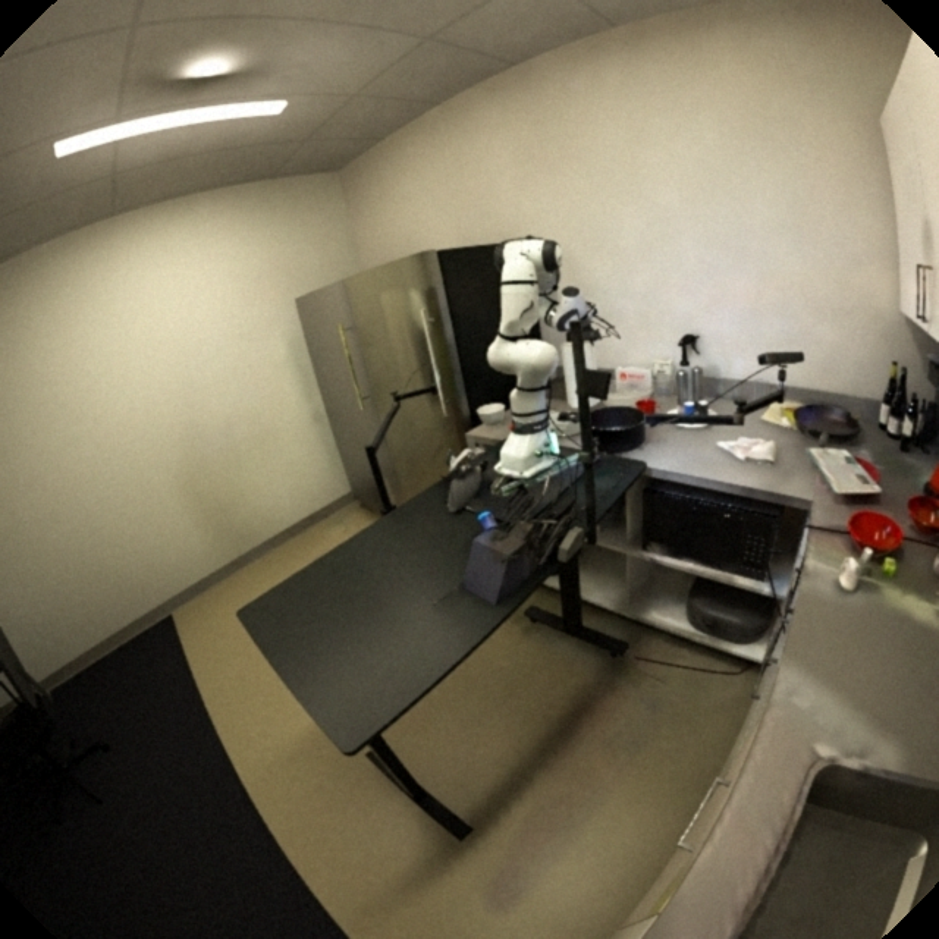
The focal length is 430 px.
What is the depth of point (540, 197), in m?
1.944
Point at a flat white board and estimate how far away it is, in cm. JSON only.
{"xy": [838, 471], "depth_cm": 97.8}
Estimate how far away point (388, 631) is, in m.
0.892
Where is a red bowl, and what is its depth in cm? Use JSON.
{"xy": [888, 530], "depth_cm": 73.0}
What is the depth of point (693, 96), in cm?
116.1
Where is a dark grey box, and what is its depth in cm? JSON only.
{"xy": [499, 580], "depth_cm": 90.5}
